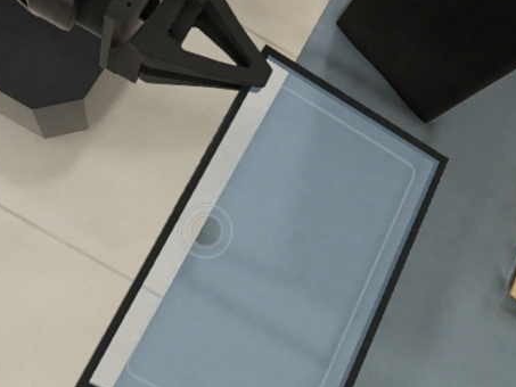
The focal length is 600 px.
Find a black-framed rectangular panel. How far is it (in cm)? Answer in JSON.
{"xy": [188, 367], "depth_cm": 34.7}
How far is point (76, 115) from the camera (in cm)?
112.2
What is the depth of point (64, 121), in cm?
113.3
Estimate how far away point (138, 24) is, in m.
1.124
